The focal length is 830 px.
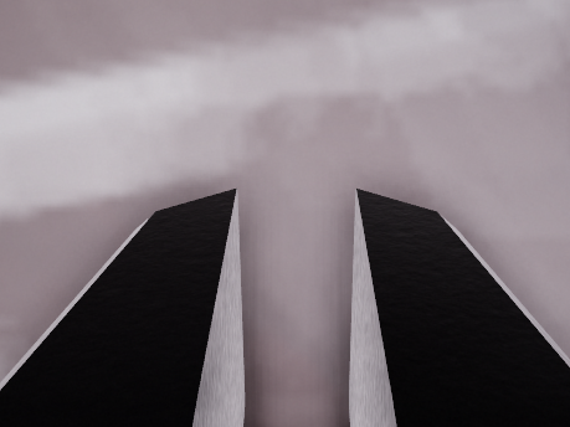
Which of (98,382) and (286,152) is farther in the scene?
(286,152)

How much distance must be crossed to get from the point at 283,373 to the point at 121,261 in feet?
0.110

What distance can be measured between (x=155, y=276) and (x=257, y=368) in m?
0.033

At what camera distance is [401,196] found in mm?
100

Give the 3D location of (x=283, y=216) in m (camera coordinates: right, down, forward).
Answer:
(0.000, 0.000, 0.099)

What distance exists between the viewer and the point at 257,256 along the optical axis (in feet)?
0.317

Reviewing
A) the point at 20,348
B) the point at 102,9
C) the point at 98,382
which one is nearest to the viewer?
the point at 98,382

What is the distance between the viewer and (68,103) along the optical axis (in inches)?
4.17

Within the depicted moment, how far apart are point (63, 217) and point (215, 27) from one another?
0.107ft

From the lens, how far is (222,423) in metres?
0.063

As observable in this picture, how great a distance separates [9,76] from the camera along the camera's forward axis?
4.25 inches

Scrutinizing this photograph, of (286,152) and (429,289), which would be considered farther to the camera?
(286,152)

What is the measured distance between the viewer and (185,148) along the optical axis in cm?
10.3

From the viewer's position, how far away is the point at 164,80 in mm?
107

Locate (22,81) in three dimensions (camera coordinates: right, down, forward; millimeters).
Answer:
(-34, -17, 107)

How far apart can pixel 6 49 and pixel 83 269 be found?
0.112ft

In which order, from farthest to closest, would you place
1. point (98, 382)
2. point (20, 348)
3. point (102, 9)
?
point (102, 9) > point (20, 348) > point (98, 382)

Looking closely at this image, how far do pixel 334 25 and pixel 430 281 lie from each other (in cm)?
6.0

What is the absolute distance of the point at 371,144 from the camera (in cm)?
10.3

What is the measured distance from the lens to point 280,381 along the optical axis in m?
0.090

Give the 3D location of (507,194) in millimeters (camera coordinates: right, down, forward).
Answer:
(27, -2, 100)

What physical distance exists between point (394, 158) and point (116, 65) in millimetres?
38

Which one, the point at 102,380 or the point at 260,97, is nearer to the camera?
the point at 102,380
